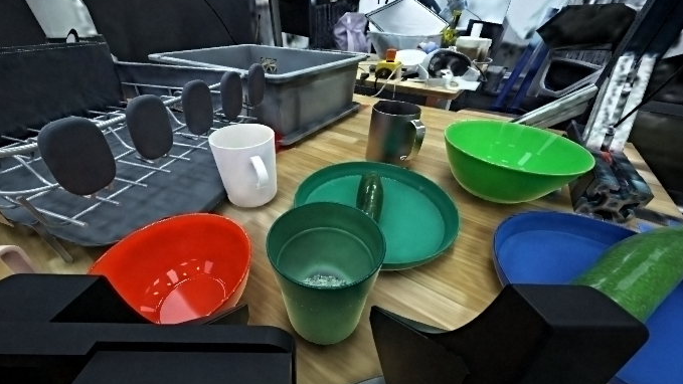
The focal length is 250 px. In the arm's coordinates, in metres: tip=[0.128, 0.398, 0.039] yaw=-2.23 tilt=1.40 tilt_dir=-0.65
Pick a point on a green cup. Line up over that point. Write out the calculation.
Green cup: at (331, 238)
Spot straight below the gripper: (310, 326)
Offset right in the picture ≈ 0.016 m
Offset up in the picture ≈ 0.061 m
Picture right, in the arm's axes = (cos(yaw), sin(yaw)) = (cos(-2.23), sin(-2.23)) = (-0.612, -0.790)
Picture up, in the arm's axes = (-sin(yaw), cos(yaw)) = (0.790, -0.612)
Move = offset right × picture right + offset up × picture up = 0.016 × (-0.612, -0.790) + 0.061 × (0.790, -0.612) = (0.038, -0.050) m
Goal = tip + move = (0.128, 0.398) + (0.038, -0.050) = (0.166, 0.348) m
Length of the move = √(0.038² + (-0.050)²) = 0.063 m
Lined up before moving (within 0.02 m)? 0.063 ≥ 0.02, so no
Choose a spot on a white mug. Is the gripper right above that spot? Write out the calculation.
White mug: at (252, 175)
Spot straight below the gripper: (310, 326)
Offset right in the picture ≈ -0.068 m
Offset up in the picture ≈ 0.156 m
Picture right, in the arm's axes = (cos(yaw), sin(yaw)) = (cos(-2.23), sin(-2.23)) = (-0.612, -0.790)
Picture up, in the arm's axes = (-sin(yaw), cos(yaw)) = (0.790, -0.612)
Move = offset right × picture right + offset up × picture up = -0.068 × (-0.612, -0.790) + 0.156 × (0.790, -0.612) = (0.165, -0.042) m
Goal = tip + move = (0.128, 0.398) + (0.165, -0.042) = (0.293, 0.356) m
Length of the move = √(0.165² + (-0.042)²) = 0.170 m
Lined up (within 0.02 m)? 0.170 ≥ 0.02, so no
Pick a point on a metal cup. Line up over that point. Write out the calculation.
Metal cup: at (393, 140)
Spot straight below the gripper: (310, 326)
Offset right in the picture ≈ 0.113 m
Offset up in the picture ≈ 0.253 m
Picture right, in the arm's axes = (cos(yaw), sin(yaw)) = (cos(-2.23), sin(-2.23)) = (-0.612, -0.790)
Picture up, in the arm's axes = (-sin(yaw), cos(yaw)) = (0.790, -0.612)
Move = offset right × picture right + offset up × picture up = 0.113 × (-0.612, -0.790) + 0.253 × (0.790, -0.612) = (0.131, -0.244) m
Goal = tip + move = (0.128, 0.398) + (0.131, -0.244) = (0.259, 0.154) m
Length of the move = √(0.131² + (-0.244)²) = 0.277 m
Lined up before moving (within 0.02 m)? 0.277 ≥ 0.02, so no
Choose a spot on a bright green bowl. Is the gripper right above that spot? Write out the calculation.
Bright green bowl: at (534, 154)
Spot straight below the gripper: (310, 326)
Offset right in the picture ≈ 0.308 m
Offset up in the picture ≈ 0.233 m
Picture right, in the arm's axes = (cos(yaw), sin(yaw)) = (cos(-2.23), sin(-2.23)) = (-0.612, -0.790)
Picture up, in the arm's axes = (-sin(yaw), cos(yaw)) = (0.790, -0.612)
Move = offset right × picture right + offset up × picture up = 0.308 × (-0.612, -0.790) + 0.233 × (0.790, -0.612) = (-0.004, -0.386) m
Goal = tip + move = (0.128, 0.398) + (-0.004, -0.386) = (0.124, 0.012) m
Length of the move = √((-0.004)² + (-0.386)²) = 0.386 m
Lined up (within 0.02 m)? 0.386 ≥ 0.02, so no
